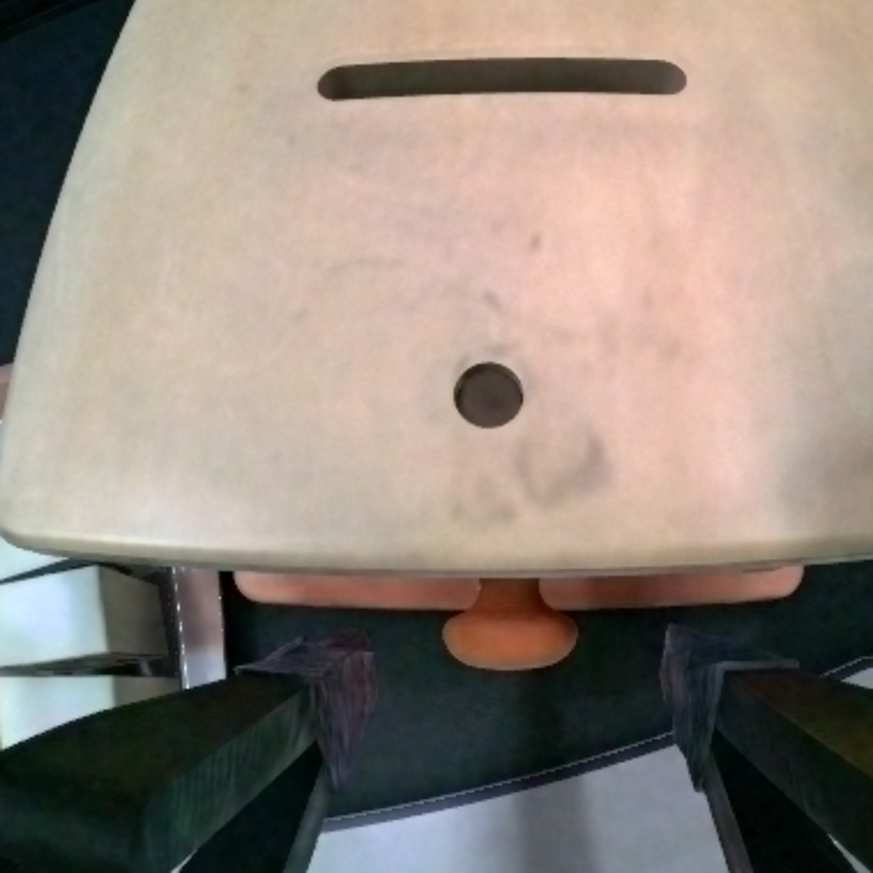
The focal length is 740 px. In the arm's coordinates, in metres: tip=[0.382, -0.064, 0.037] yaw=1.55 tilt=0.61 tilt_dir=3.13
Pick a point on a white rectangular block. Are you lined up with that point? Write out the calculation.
White rectangular block: pixel (49, 606)
Where the gripper would land if lowered vertically: (519, 645)
Offset right in the image ≈ -0.112 m
Offset up in the image ≈ 0.002 m
Image right, in the arm's axes = (cos(yaw), sin(yaw)) = (cos(1.55), sin(1.55)) = (0.021, 1.000)
Image up, in the arm's axes = (-sin(yaw), cos(yaw)) = (-1.000, 0.021)
Move = offset right × image right + offset up × image up = -0.112 × (0.021, 1.000) + 0.002 × (-1.000, 0.021) = (-0.004, -0.112) m
Goal = tip + move = (0.382, -0.064) + (-0.004, -0.112) = (0.378, -0.176) m
Distance to move = √((-0.004)² + (-0.112)²) = 0.112 m
Lined up (within 0.02 m)? 0.112 ≥ 0.02, so no
